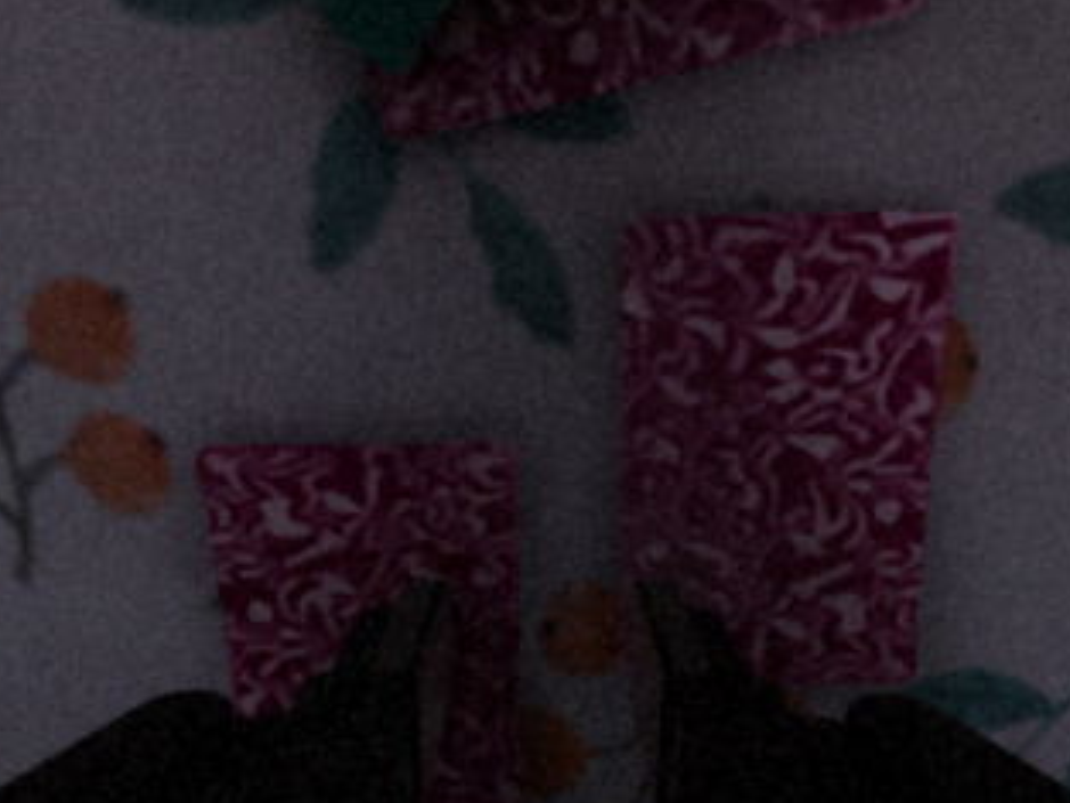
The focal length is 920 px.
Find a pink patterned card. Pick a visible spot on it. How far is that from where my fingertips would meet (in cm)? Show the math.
Where the fingertips would meet: pixel (540, 647), depth ≈ 15.4 cm
Pink patterned card: pixel (815, 534), depth ≈ 17.2 cm
Forward = object depth − fingertip depth = 17.2 − 15.4 = 1.8 cm
Right of the fingertips ≈ 5.1 cm
Down from the fingertips ≈ -1.9 cm
Total distance = √(forward² + right² + down²) = √(1.8² + 5.1² + (-1.9)²) = 5.7 cm
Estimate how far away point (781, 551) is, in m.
0.173
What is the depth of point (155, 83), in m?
0.150
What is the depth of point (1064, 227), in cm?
15.8
